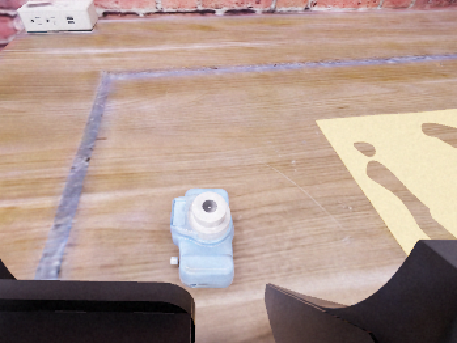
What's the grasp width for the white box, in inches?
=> 2.9
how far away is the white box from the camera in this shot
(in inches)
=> 20.9
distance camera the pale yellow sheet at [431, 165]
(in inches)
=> 11.9
